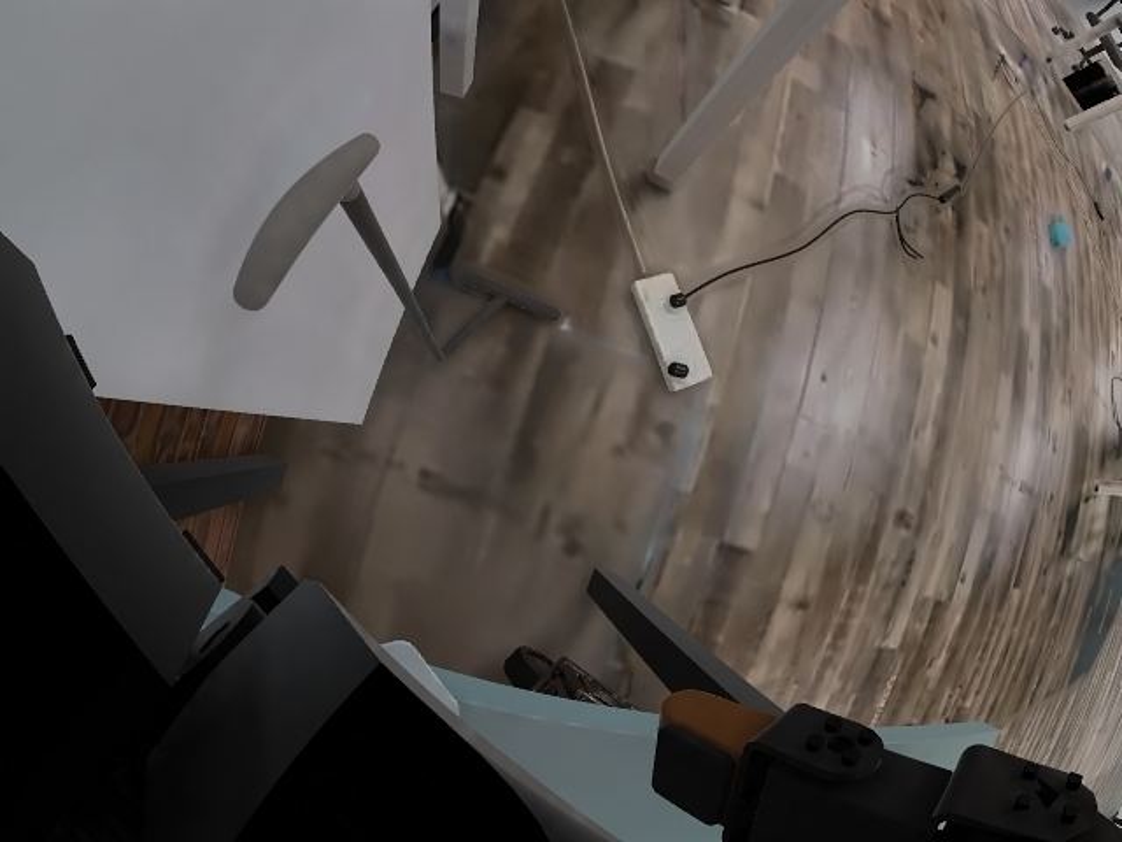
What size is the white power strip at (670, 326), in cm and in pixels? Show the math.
True size ≈ 21.9 cm
Endpoints: (652, 277), (692, 384)
Apparent size = √((692 − 652)² + (384 − 277)²) = 114 px
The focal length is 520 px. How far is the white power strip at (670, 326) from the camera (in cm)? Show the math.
Depth = focal length × true size ÷ apparent size = 520 × 21.9 ÷ 114 = 99.9 cm
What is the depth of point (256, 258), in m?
0.221
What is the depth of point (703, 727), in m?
0.099
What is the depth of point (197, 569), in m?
0.021
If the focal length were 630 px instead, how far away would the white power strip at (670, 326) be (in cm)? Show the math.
Depth = focal length × true size ÷ apparent size = 630 × 21.9 ÷ 114 = 121.0 cm
